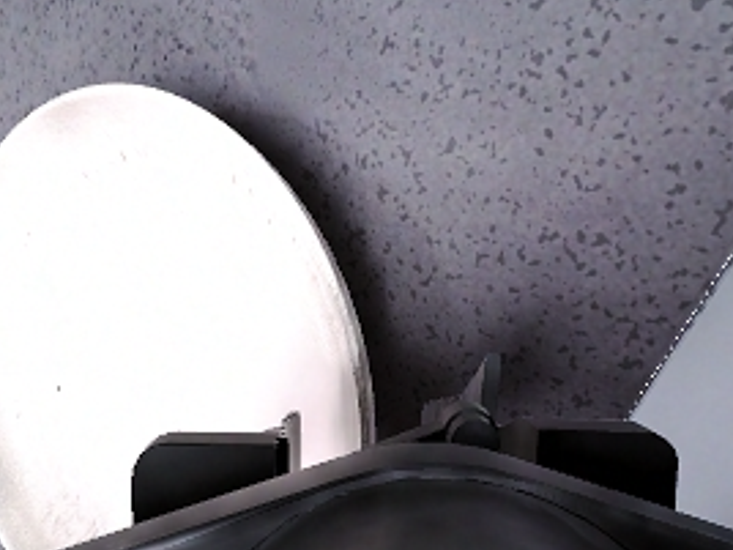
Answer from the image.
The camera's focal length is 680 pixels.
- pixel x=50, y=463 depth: 27 cm.
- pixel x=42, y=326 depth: 26 cm.
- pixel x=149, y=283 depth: 23 cm.
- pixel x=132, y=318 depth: 24 cm.
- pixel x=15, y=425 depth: 27 cm.
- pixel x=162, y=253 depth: 23 cm.
